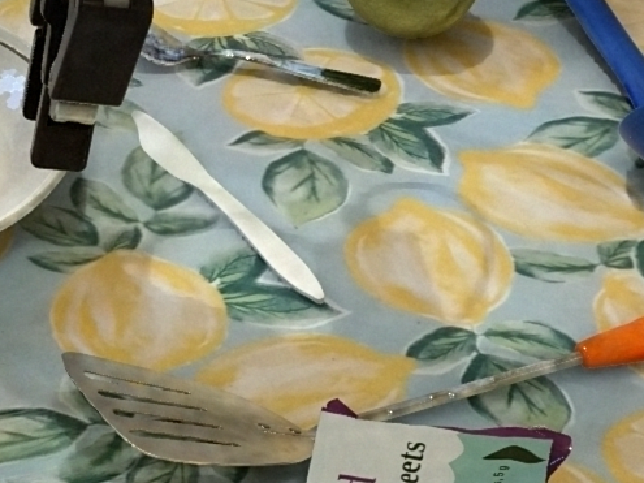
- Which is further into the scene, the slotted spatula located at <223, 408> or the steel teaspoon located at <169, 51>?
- the steel teaspoon
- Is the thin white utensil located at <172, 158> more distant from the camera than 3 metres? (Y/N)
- N
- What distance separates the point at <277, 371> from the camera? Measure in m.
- approx. 1.060 metres
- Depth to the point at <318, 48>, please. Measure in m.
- approx. 1.264 metres
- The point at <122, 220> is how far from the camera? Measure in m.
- approx. 1.140 metres
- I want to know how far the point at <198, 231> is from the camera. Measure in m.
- approx. 1.137 metres
